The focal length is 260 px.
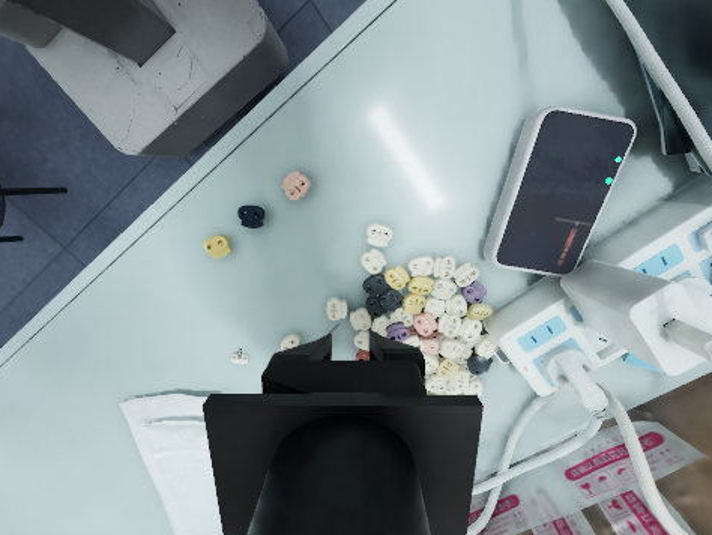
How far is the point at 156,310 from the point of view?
228mm

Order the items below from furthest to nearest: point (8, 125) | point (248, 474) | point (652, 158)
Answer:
point (8, 125)
point (652, 158)
point (248, 474)

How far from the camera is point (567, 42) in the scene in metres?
0.158

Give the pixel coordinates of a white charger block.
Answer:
(658, 337)

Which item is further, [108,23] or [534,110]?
[108,23]

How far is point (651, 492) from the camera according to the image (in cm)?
15.4

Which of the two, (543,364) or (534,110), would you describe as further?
(543,364)

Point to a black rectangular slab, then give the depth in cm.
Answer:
(521, 236), 18.0 cm

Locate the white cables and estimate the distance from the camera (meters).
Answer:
[625, 424], 0.168 meters

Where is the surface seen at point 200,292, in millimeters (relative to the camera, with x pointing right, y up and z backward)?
(-130, -20, -221)

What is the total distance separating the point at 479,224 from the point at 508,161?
0.153ft

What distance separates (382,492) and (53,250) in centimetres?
154.3

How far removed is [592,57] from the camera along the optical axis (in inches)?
6.30

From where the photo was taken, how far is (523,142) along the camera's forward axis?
0.166m

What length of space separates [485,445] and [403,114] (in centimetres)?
32.0

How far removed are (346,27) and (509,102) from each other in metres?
0.115

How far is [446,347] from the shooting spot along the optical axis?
8.63 inches

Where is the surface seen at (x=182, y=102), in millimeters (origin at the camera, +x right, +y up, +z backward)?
(-421, 402, -630)

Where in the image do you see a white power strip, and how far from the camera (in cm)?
(524, 343), 19.7 cm

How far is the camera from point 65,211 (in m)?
0.985

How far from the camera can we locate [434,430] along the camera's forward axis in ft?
0.325
